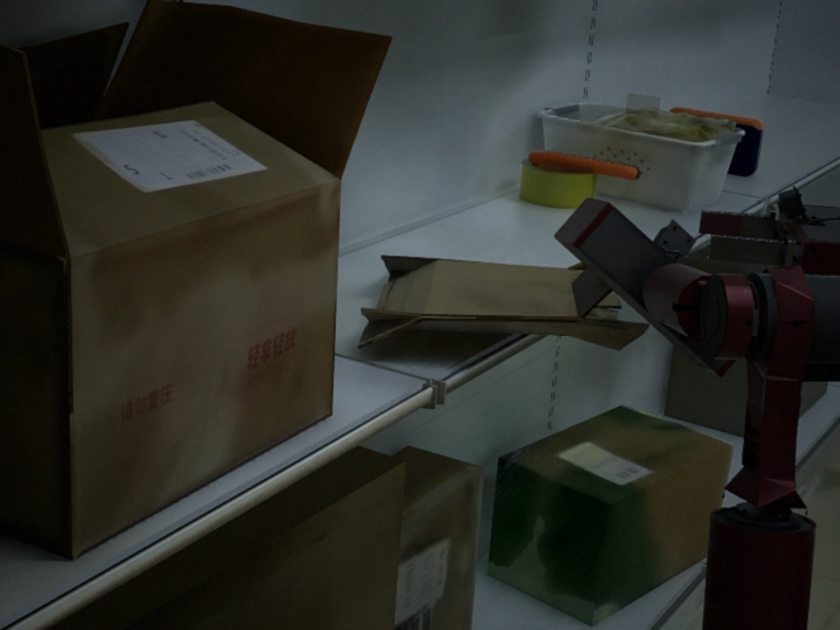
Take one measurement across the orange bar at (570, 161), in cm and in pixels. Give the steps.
Physical size ≈ 15.0 cm
Opposite edges: (529, 155), (639, 173)
Size in pixels = √((639 - 529)² + (173 - 155)²) = 111 px
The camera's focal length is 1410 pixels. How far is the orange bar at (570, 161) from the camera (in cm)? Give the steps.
Depth = focal length · physical size / size in pixels = 1410 · 15.0 / 111 = 190.5 cm
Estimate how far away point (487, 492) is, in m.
2.068
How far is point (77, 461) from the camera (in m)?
0.857
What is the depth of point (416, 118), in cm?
164.9
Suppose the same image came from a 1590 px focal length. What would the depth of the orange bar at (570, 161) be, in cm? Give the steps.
Depth = focal length · physical size / size in pixels = 1590 · 15.0 / 111 = 214.9 cm
